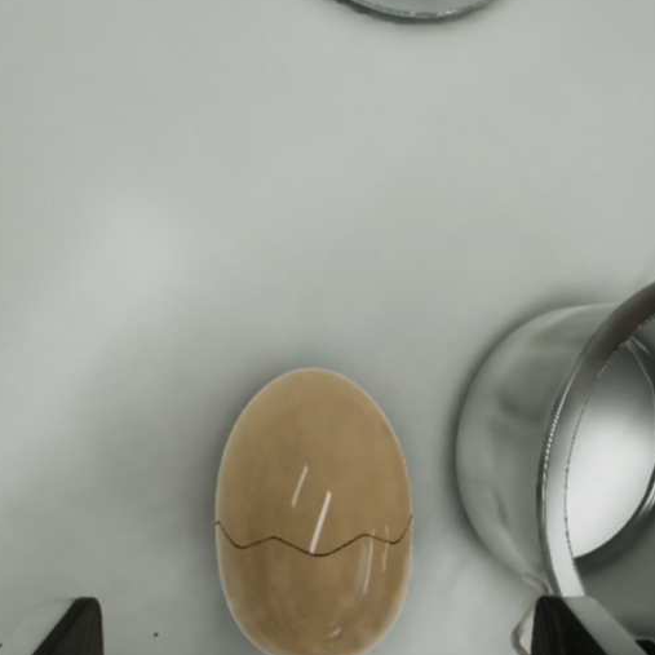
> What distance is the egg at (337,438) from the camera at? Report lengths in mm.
102 mm
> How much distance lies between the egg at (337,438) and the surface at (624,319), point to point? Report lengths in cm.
6.8 cm
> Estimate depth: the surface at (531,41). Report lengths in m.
0.167 m
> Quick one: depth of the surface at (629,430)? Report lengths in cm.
17.7 cm
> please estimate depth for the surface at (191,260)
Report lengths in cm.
13.1 cm
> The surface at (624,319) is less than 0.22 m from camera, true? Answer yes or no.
yes
